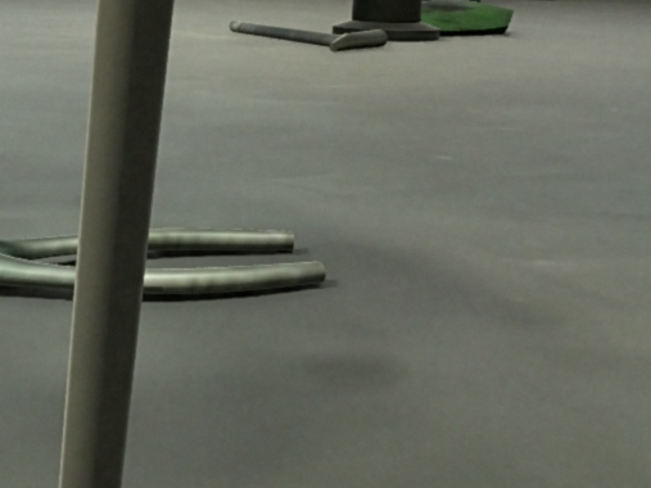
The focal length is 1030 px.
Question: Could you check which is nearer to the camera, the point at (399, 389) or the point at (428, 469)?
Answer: The point at (428, 469).

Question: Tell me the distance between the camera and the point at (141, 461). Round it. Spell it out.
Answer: Twenty-one centimetres.

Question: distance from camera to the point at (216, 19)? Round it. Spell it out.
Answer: One hundred sixty-four centimetres.

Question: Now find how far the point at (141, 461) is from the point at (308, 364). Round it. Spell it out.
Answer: Six centimetres.

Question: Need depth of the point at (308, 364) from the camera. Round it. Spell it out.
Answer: Twenty-six centimetres.

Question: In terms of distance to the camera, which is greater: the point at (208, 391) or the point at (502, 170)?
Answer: The point at (502, 170).

